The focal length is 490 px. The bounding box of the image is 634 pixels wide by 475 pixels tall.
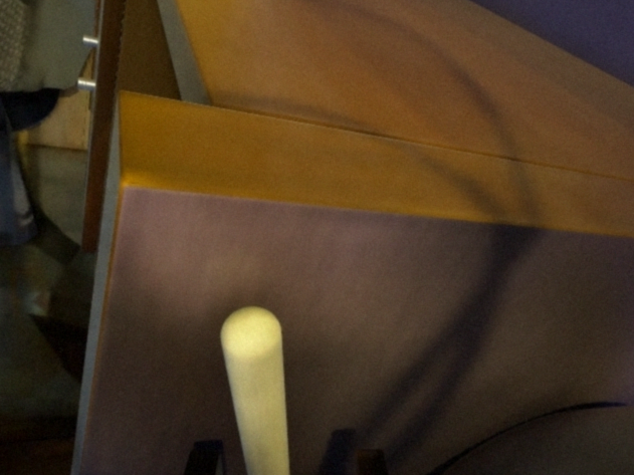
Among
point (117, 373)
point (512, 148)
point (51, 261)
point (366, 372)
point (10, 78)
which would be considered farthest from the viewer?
point (51, 261)

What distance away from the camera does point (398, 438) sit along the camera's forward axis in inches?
6.36

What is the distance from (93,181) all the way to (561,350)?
462 millimetres

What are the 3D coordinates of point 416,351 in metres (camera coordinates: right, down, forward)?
(0.026, 0.030, 0.129)

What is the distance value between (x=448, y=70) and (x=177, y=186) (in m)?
0.171

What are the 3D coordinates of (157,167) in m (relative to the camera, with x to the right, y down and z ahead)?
(-0.026, -0.011, 0.077)

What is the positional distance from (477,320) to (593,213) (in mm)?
41

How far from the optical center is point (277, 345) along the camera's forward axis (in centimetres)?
8.9

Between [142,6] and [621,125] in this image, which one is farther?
[142,6]

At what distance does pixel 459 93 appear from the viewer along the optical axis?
18.5 centimetres

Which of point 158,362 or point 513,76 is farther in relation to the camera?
point 513,76

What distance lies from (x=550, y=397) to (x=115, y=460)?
146mm

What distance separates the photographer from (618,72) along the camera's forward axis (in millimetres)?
441

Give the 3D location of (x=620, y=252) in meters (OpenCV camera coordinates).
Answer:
(0.079, 0.004, 0.129)

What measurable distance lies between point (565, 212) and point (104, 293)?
0.107 m

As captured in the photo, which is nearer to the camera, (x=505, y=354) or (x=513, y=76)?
(x=505, y=354)

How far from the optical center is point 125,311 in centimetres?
8.8

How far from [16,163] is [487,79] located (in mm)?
1613

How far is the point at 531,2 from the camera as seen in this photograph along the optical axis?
20.88 inches

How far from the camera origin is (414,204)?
0.321 feet

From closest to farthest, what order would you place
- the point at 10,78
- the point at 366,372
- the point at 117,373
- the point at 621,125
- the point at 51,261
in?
the point at 117,373 < the point at 366,372 < the point at 621,125 < the point at 10,78 < the point at 51,261

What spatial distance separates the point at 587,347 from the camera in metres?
0.162

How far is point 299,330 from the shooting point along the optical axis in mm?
108
